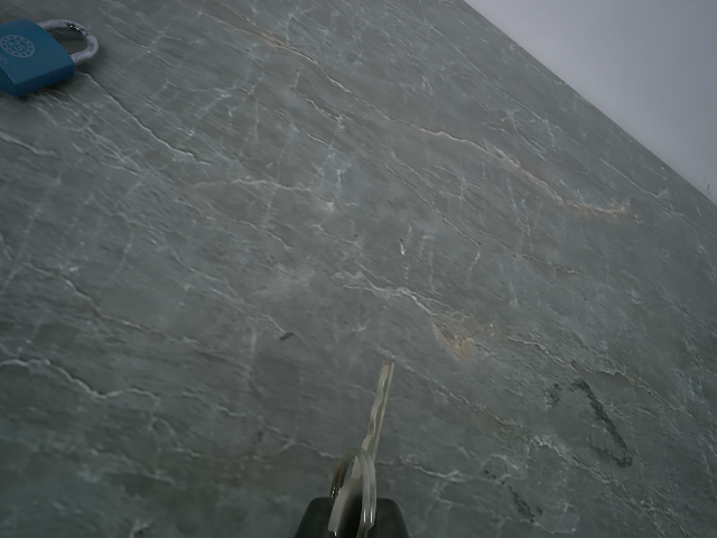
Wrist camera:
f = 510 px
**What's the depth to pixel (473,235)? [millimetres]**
263

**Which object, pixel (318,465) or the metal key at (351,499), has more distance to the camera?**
pixel (318,465)

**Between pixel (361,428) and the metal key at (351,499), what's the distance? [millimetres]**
93

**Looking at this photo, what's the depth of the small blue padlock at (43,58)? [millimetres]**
182

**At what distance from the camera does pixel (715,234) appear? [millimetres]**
409

